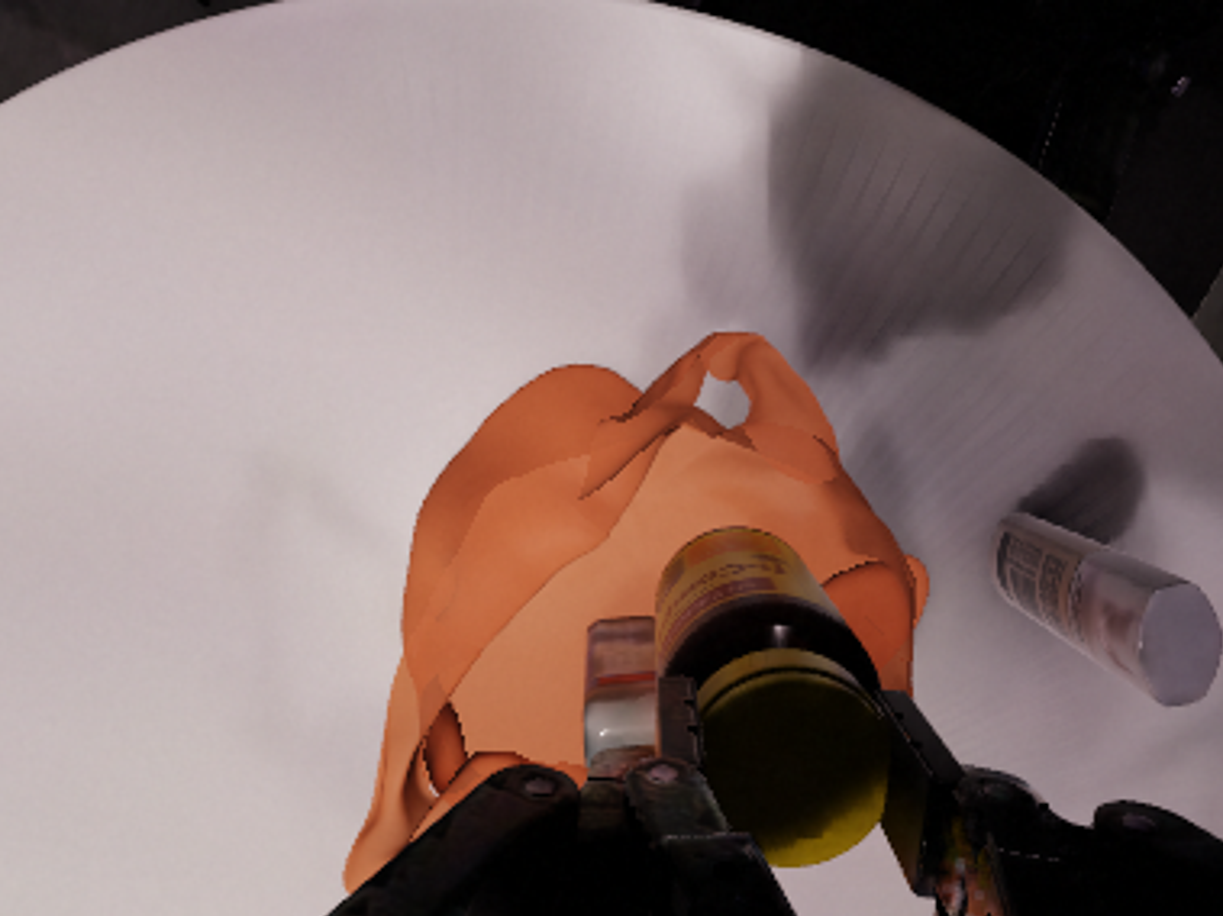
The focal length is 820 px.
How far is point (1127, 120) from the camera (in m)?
0.424
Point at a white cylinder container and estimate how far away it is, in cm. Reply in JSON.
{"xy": [1021, 578], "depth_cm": 36.5}
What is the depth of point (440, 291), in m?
0.368
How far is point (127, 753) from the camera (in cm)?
41.2
